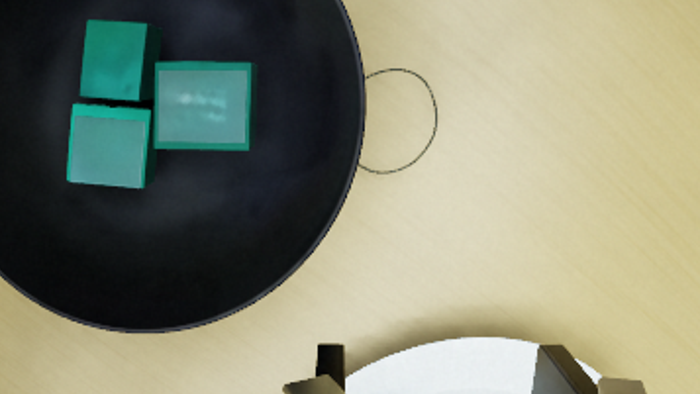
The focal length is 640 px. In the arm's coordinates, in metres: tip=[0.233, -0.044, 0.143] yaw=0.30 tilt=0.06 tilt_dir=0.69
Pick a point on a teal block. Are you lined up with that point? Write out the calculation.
Teal block: at (100, 149)
Going straight down, the gripper lands at: (375, 250)
Error right in the image: about -0.120 m
Error up in the image: about 0.051 m
Image right, in the arm's axes = (cos(yaw), sin(yaw)) = (cos(0.30), sin(0.30)) = (0.955, 0.296)
Image up, in the arm's axes = (-sin(yaw), cos(yaw)) = (-0.296, 0.955)
Move = error right * image right + error up * image up = -0.120 * (0.955, 0.296) + 0.051 * (-0.296, 0.955) = (-0.130, 0.013) m
New position = tip + move = (0.233, -0.044) + (-0.130, 0.013) = (0.103, -0.031) m
Length of the move = sqrt((-0.130)^2 + 0.013^2) = 0.131 m
Lined up (within 0.02 m)? 0.131 >= 0.02, so no
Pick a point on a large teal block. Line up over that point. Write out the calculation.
Large teal block: at (220, 100)
Going straight down, the gripper lands at: (375, 250)
Error right in the image: about -0.069 m
Error up in the image: about 0.071 m
Image right, in the arm's axes = (cos(yaw), sin(yaw)) = (cos(0.30), sin(0.30)) = (0.955, 0.296)
Image up, in the arm's axes = (-sin(yaw), cos(yaw)) = (-0.296, 0.955)
Move = error right * image right + error up * image up = -0.069 * (0.955, 0.296) + 0.071 * (-0.296, 0.955) = (-0.087, 0.047) m
New position = tip + move = (0.233, -0.044) + (-0.087, 0.047) = (0.146, 0.003) m
Length of the move = sqrt((-0.087)^2 + 0.047^2) = 0.099 m
Lined up to begin with (within 0.02 m)? 0.099 >= 0.02, so no
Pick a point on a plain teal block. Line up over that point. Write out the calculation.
Plain teal block: at (118, 59)
Going straight down, the gripper lands at: (375, 250)
Error right in the image: about -0.110 m
Error up in the image: about 0.087 m
Image right, in the arm's axes = (cos(yaw), sin(yaw)) = (cos(0.30), sin(0.30)) = (0.955, 0.296)
Image up, in the arm's axes = (-sin(yaw), cos(yaw)) = (-0.296, 0.955)
Move = error right * image right + error up * image up = -0.110 * (0.955, 0.296) + 0.087 * (-0.296, 0.955) = (-0.131, 0.051) m
New position = tip + move = (0.233, -0.044) + (-0.131, 0.051) = (0.102, 0.007) m
Length of the move = sqrt((-0.131)^2 + 0.051^2) = 0.141 m
Lined up to begin with (within 0.02 m)? 0.141 >= 0.02, so no
